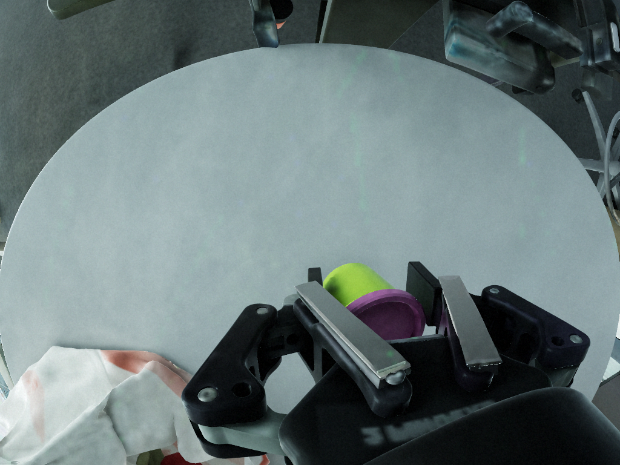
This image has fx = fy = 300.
Q1. Let me know whether the spot at pixel (364,62) is farther from the camera than 10 in. Answer yes or no.
A1. No

Q2. Let me know whether the spot at pixel (183,186) is farther from the camera than 19 in. Answer yes or no.
A2. No

Q3. Let me know whether the spot at pixel (359,64) is farther from the camera than 5 in. Answer yes or no.
A3. Yes

Q4. Let me know whether the spot at pixel (373,18) is farther from the camera than 8 in. Answer yes or no.
A4. Yes

Q5. Let me know whether the spot at pixel (235,398) is farther from the camera than 5.9 in. Answer yes or no.
A5. No

Q6. Let me know whether the spot at pixel (392,140) is farther from the camera than 10 in. Answer yes or no.
A6. No

